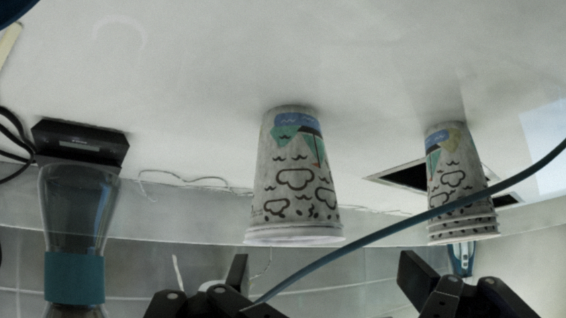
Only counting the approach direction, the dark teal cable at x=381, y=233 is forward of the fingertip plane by 9 cm.
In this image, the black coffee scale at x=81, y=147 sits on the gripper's left.
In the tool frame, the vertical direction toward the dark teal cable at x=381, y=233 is down.
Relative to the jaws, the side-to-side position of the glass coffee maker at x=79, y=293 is 27 cm to the left.
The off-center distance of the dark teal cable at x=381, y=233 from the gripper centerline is 7 cm to the right.
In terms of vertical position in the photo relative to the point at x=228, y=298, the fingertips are further up.
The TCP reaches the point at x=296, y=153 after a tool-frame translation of 1 cm to the left, 6 cm up and 9 cm forward.
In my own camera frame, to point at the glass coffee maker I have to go down.
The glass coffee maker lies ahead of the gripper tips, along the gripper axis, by 9 cm.
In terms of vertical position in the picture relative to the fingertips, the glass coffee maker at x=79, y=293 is further down.
